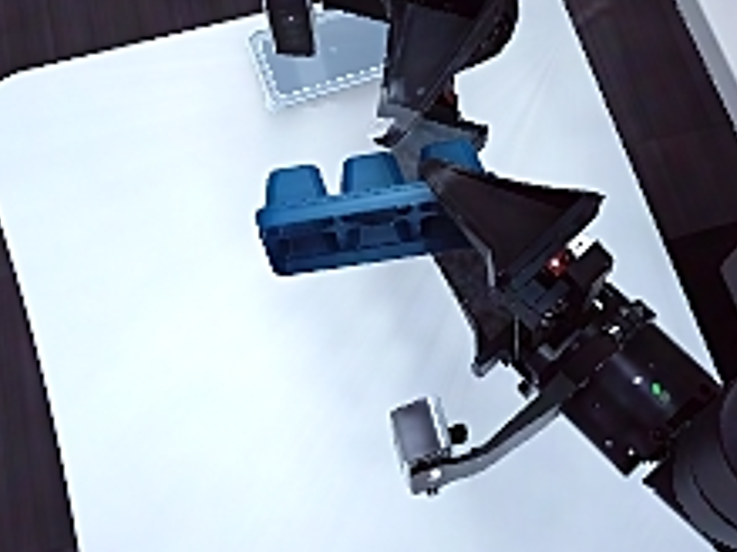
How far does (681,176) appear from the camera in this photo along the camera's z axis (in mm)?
1471

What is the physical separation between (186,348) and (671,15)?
1.116 metres

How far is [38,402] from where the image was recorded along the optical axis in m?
1.316

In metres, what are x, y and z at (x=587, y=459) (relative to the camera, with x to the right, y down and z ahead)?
(0.138, 0.117, 0.684)

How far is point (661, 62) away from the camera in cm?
153.6

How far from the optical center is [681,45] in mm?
1548

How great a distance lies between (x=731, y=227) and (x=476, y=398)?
2.442 ft

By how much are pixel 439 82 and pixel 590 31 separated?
1152 millimetres

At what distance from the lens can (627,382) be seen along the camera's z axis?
447 mm

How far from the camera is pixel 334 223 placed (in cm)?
50.1

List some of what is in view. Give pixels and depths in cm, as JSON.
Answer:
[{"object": "dark blue ice cube tray", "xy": [371, 186], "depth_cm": 48.2}]

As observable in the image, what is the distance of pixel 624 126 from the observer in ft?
4.908

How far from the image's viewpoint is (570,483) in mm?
678

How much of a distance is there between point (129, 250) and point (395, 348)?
19.7 centimetres

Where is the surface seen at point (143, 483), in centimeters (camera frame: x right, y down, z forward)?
(-14.6, 13.4, 66.5)
